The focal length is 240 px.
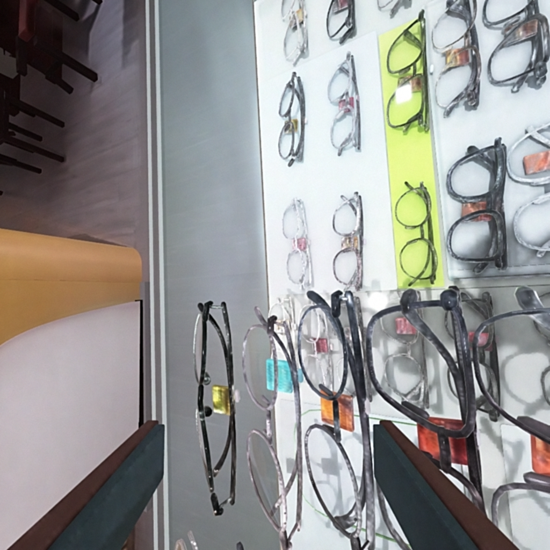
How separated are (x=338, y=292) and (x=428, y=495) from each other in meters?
0.092

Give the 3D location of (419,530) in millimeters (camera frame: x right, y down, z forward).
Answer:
(37, 65, 62)

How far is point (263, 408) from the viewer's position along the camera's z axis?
0.159 meters

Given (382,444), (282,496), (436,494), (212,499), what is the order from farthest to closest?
(212,499) → (282,496) → (382,444) → (436,494)

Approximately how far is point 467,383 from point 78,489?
0.145m

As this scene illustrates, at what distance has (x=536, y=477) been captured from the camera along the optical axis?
4.36 inches

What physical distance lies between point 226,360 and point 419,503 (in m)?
0.150

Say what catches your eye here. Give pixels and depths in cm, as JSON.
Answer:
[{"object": "dark eyeglass frames", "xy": [324, 450], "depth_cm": 14.5}, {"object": "black frames", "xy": [426, 359], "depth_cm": 12.3}, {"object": "translucent eyeglass frames", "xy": [266, 464], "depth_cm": 15.5}]

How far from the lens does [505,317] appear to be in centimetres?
11.9

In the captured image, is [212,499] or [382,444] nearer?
[382,444]

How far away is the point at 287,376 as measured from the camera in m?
0.171

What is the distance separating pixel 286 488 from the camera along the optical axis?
0.165m

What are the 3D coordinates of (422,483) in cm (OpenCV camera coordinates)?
(3.9, 5.5, 6.3)

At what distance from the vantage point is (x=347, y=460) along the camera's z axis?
12.9 centimetres

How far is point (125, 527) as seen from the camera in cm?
6.7

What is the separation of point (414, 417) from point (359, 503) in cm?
5.2

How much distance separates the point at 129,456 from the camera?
7.3 cm

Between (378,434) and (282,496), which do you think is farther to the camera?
(282,496)
